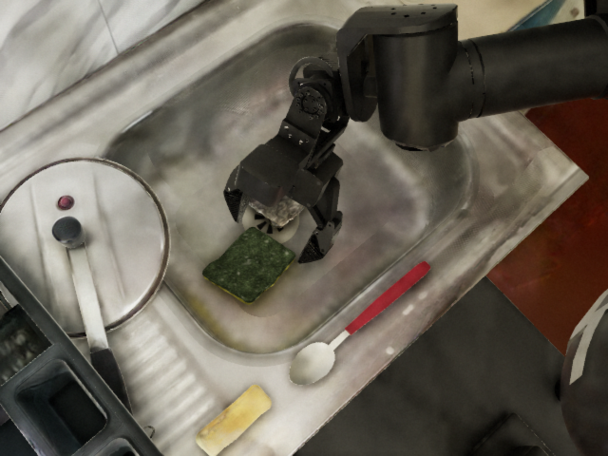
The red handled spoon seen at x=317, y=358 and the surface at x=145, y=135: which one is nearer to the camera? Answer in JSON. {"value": "red handled spoon seen at x=317, y=358"}
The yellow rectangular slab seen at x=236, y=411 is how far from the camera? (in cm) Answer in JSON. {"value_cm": 63.5}
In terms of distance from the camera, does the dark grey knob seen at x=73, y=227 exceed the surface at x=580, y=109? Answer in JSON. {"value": false}
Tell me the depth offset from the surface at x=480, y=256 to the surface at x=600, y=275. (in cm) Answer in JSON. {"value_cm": 88.9}
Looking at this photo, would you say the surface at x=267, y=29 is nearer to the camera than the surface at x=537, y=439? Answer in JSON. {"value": true}
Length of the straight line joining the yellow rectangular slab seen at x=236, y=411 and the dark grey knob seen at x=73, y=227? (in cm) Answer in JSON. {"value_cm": 25.4}
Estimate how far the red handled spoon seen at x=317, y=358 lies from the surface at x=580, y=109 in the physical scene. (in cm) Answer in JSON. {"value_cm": 143.3}
